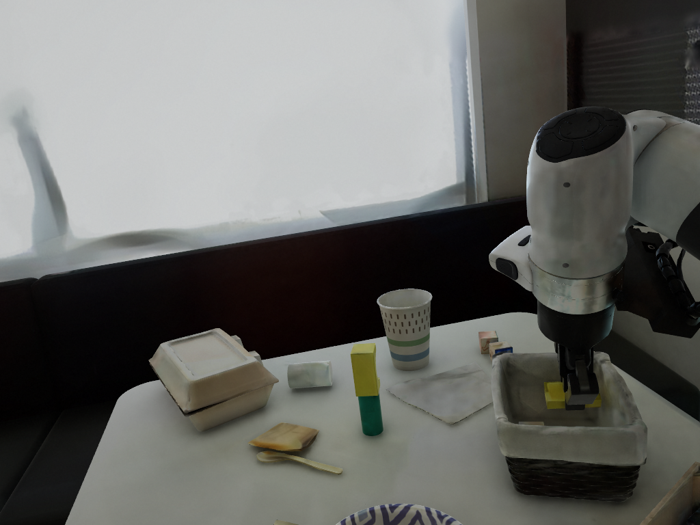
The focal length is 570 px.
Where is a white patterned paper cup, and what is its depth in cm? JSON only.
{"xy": [399, 320], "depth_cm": 88.7}
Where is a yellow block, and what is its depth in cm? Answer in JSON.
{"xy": [555, 389], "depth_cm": 69.0}
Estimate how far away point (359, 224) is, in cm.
160.1
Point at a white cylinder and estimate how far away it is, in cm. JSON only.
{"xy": [303, 371], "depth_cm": 89.2}
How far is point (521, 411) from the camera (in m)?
0.738
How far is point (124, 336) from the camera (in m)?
1.507
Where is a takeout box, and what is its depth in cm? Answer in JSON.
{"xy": [216, 364], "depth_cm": 85.5}
